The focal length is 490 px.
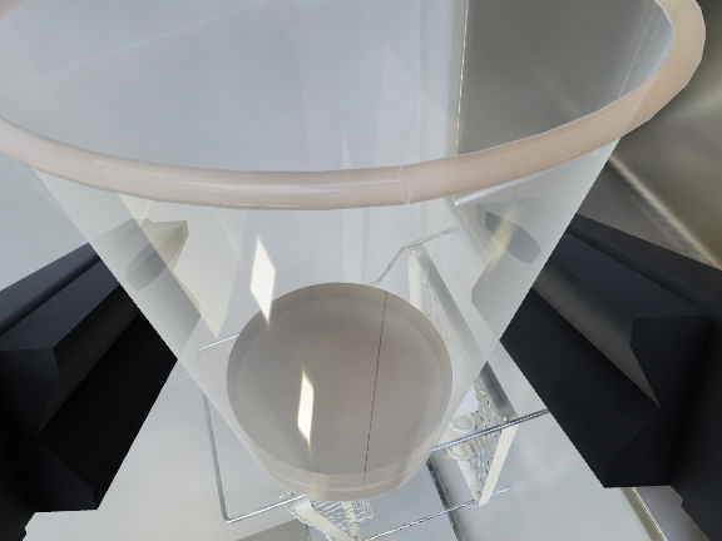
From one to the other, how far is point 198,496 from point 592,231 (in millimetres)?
1726

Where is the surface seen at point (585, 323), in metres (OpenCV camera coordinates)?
(0.028, 0.007, 0.065)

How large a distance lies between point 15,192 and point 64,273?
0.504m

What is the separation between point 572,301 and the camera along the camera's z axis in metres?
0.065

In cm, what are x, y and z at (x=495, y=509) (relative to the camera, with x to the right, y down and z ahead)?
(25.5, 45.9, 97.2)

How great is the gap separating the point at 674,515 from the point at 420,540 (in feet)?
4.881

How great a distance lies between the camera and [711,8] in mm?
390

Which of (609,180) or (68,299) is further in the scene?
(609,180)

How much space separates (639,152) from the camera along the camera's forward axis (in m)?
0.514

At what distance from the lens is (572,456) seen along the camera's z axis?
495mm

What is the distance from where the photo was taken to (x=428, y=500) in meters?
1.744

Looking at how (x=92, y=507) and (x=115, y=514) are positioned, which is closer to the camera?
(x=92, y=507)

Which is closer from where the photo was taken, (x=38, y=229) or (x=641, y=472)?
(x=641, y=472)

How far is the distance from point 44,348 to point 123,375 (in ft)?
0.076

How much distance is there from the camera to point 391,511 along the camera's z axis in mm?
1736

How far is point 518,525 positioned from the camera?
831mm

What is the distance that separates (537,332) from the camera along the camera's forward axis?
0.081m

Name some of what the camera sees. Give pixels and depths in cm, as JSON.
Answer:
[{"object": "steel sink", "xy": [631, 497], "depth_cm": 40.3}]
